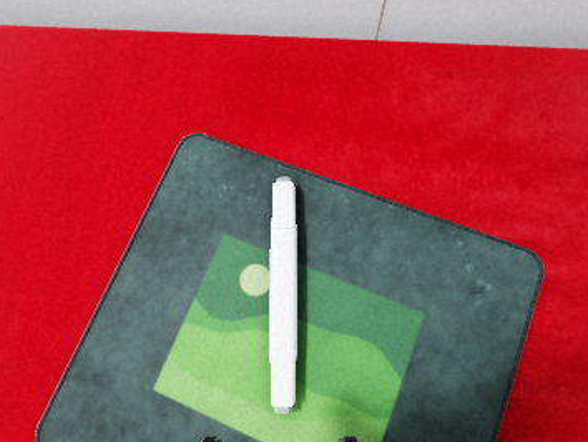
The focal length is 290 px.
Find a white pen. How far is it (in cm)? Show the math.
Location: (281, 263)
Edges: (283, 229), (283, 348)
Span in the image = 348 − 229 = 119 px
True span ≈ 7.6 cm
Depth = focal length × true span ÷ span in the image = 290 × 7.6 ÷ 119 = 18.5 cm
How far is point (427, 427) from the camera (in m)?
0.183
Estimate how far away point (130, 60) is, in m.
0.245
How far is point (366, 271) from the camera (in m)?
0.202
